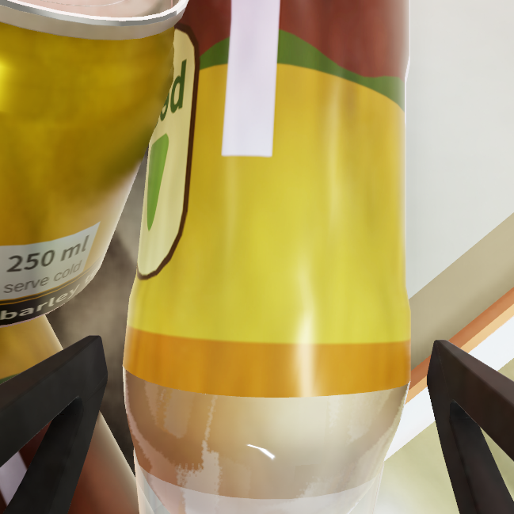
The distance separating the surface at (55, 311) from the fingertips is ten centimetres.
